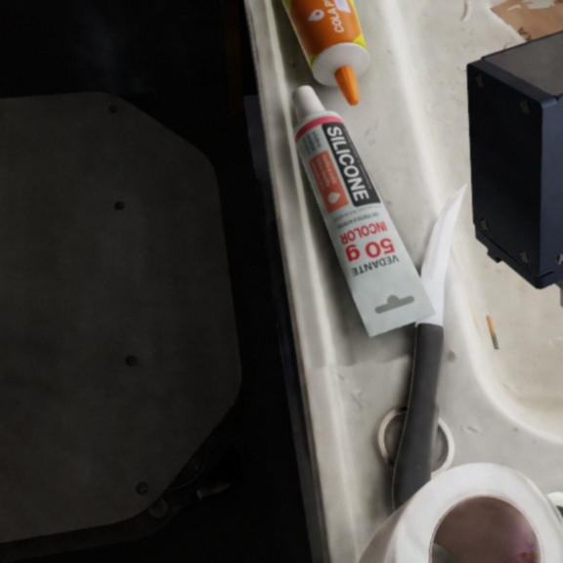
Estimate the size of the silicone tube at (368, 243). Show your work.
Physical size ≈ 12.9 cm
Opposite edges: (315, 117), (403, 326)
Size in the image = √((403 - 315)² + (326 - 117)²) = 227 px
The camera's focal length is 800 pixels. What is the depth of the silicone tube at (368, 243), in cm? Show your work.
Distance = focal length × physical size / size in the image = 800 × 12.9 / 227 = 45.5 cm
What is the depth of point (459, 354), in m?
0.45
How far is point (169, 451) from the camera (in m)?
0.84
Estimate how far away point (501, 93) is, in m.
0.26
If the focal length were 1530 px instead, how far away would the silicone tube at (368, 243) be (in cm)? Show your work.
Distance = focal length × physical size / size in the image = 1530 × 12.9 / 227 = 86.9 cm
